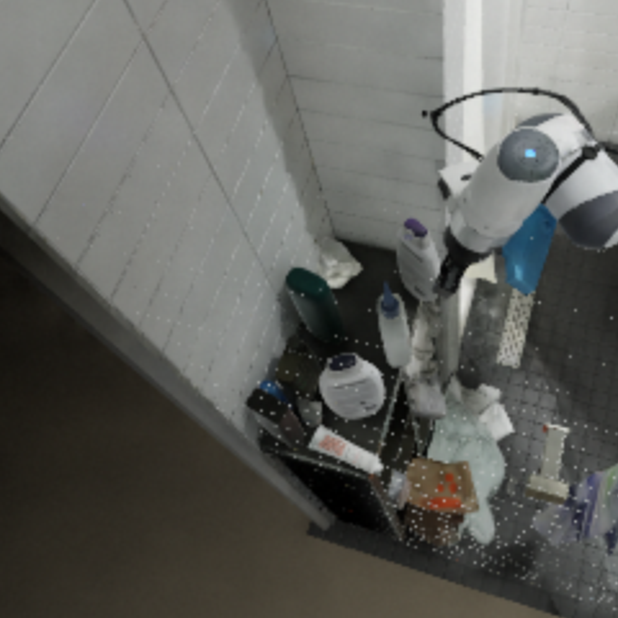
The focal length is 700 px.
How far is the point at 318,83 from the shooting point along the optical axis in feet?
3.330

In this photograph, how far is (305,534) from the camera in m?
2.181

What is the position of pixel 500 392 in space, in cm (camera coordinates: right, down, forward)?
(60.6, 25.7, 218.4)

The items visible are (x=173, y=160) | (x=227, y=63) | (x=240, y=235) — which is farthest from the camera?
(x=240, y=235)

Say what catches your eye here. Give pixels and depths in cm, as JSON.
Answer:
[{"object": "white lotion bottle", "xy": [369, 400], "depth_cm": 121.7}]

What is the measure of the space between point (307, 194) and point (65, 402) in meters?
1.625

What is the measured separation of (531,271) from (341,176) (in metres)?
0.433

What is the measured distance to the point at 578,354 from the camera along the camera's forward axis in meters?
2.191

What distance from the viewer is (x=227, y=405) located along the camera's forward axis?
3.645 feet

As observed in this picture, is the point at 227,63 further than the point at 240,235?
No

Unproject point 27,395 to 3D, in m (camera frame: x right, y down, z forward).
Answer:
(-0.983, 0.294, 2.559)

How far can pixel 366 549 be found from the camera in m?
2.073

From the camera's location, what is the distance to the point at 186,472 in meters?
2.332

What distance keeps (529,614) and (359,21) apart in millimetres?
1728

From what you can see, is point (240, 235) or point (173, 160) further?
point (240, 235)

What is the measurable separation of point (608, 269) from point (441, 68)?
1.625 metres

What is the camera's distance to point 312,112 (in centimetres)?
108.3

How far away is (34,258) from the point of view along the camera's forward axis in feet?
2.086
